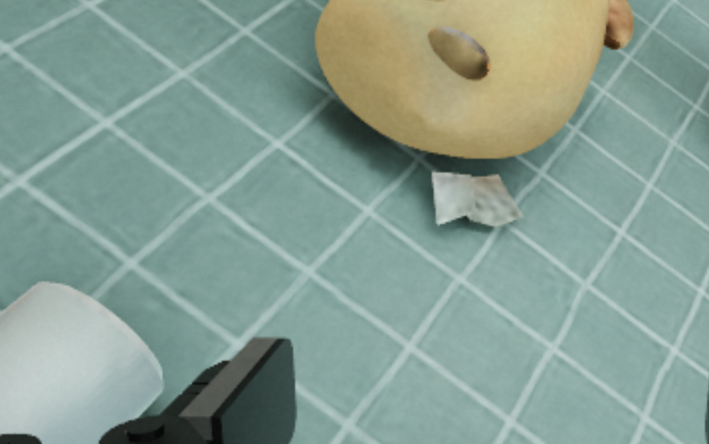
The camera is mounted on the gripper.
Prompt: Please tell me the depth of the yellow plush toy at (515, 26) as seen from the camera. Report lengths in centimeters.
Response: approx. 25.6 centimetres

Prompt: Please compute the straight-line distance between the point at (428, 60) and the yellow plush toy at (515, 26). Report lengths in centimeters.
Response: approx. 3.4 centimetres

Prompt: Is it the case that the point at (193, 443) lies farther from the camera than the point at (428, 60)? Return a boolean.
Response: false

Prompt: Between the point at (545, 397) and the point at (133, 157), what's the distance (centimeters)?
Response: approx. 18.0 centimetres

Prompt: Give me the range from the camera to the point at (545, 349). Report lengths in centimeters.
Response: approx. 28.1 centimetres

Prompt: How far is the point at (545, 349) to the point at (193, 443) (centimeters)?
Response: approx. 20.2 centimetres

Prompt: Tell me how far into the scene the point at (240, 308) sits, measured from the camera. Report lengths in centimeters.
Response: approx. 26.8 centimetres

